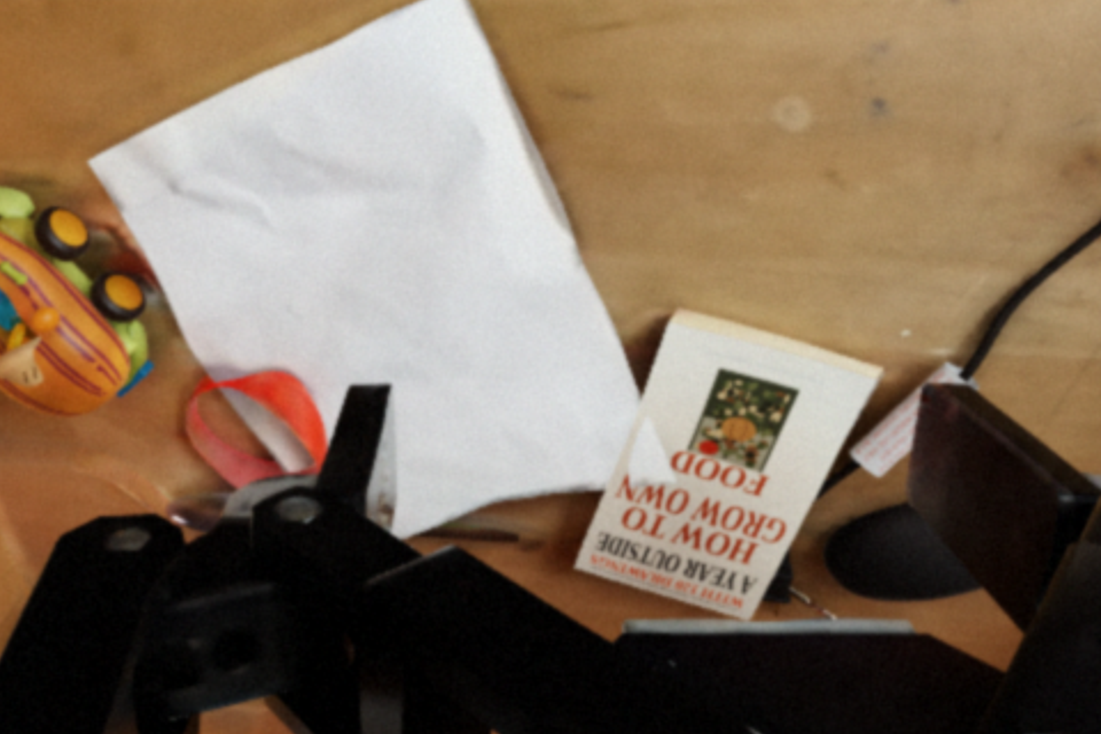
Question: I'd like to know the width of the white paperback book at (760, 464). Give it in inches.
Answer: 4.1 inches

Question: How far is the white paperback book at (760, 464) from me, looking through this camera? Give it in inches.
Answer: 19.7 inches

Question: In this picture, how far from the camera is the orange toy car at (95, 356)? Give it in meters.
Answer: 0.489 meters

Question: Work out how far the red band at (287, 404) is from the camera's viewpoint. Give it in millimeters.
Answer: 524 millimeters

